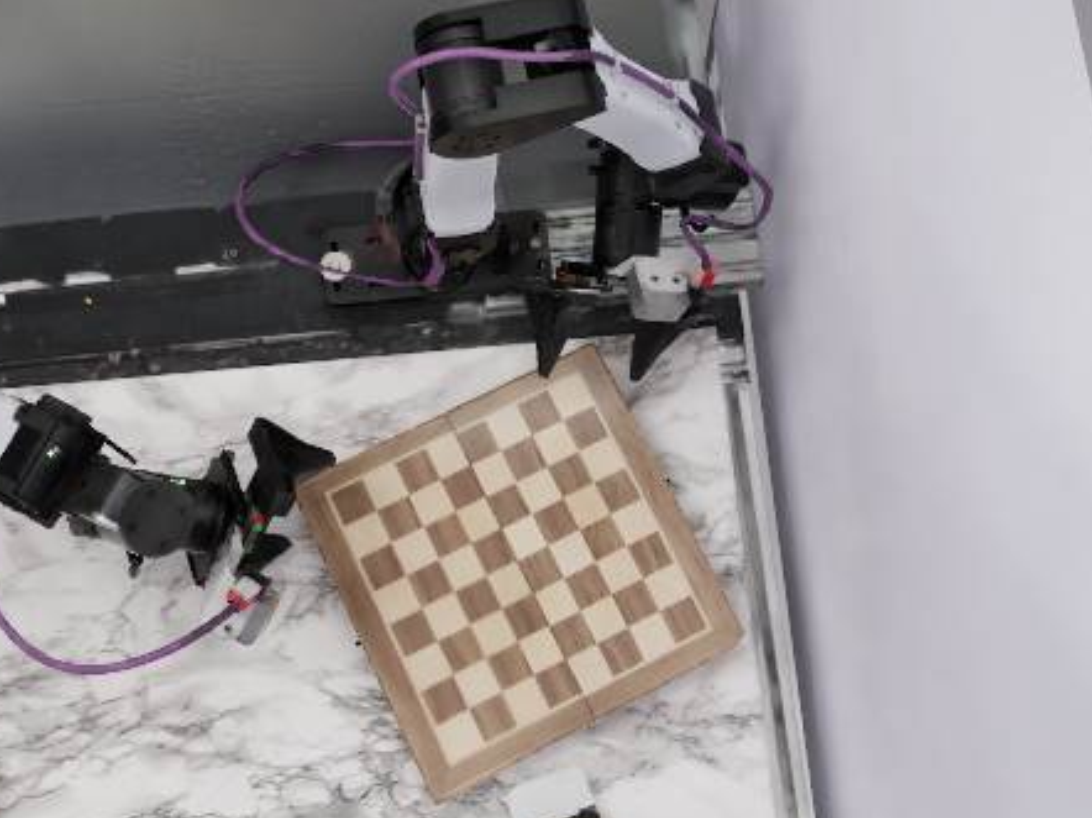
How wide must the gripper open to fit around the wooden chess board at 562,507? No need to be exact.
0.3 m
What distance is the wooden chess board at 562,507 from the camera at?
A) 1.0 m
B) 0.6 m
C) 1.6 m
D) 2.6 m
C) 1.6 m
